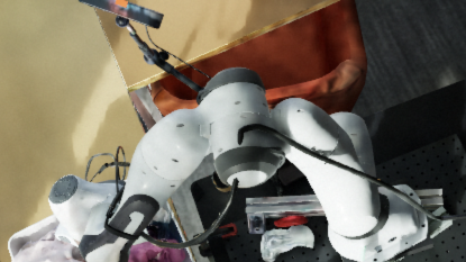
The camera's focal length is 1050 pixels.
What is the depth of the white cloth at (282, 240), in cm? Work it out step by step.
Real span ≈ 12.5 cm
Edges: (260, 249), (310, 231)
Span in pixels = √((310 - 260)² + (249 - 231)²) = 53 px
Distance = focal length · real span / span in pixels = 1050 · 12.5 / 53 = 247.6 cm
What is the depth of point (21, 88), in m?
2.78
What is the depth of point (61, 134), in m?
2.70
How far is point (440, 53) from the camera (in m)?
3.45
